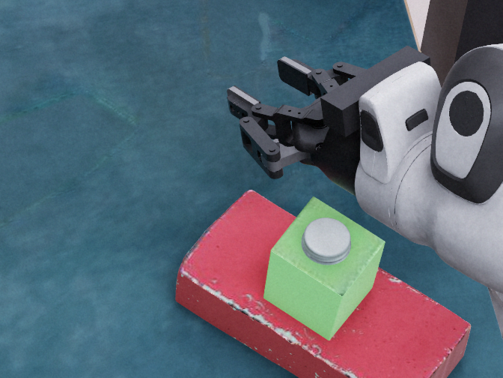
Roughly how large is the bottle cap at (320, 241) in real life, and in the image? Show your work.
Real span ≈ 4.0 cm
Opposite edges: (301, 241), (351, 241)
Apparent span = 351 - 301 = 50 px
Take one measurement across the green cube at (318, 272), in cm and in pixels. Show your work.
Real span ≈ 9.6 cm
Opposite edges: (291, 315), (352, 221)
Apparent span = √((352 - 291)² + (315 - 221)²) = 112 px
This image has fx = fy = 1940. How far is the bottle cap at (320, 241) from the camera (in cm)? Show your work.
Distance = focal length · real span / apparent span = 1940 · 4.0 / 50 = 155.2 cm
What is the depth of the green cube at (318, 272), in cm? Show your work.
Distance = focal length · real span / apparent span = 1940 · 9.6 / 112 = 166.3 cm
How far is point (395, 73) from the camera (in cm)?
146.1
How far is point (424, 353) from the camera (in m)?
1.622
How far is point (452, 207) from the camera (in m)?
1.411
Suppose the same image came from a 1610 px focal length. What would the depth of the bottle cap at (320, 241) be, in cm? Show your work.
Distance = focal length · real span / apparent span = 1610 · 4.0 / 50 = 128.8 cm
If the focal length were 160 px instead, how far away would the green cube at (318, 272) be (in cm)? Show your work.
Distance = focal length · real span / apparent span = 160 · 9.6 / 112 = 13.7 cm
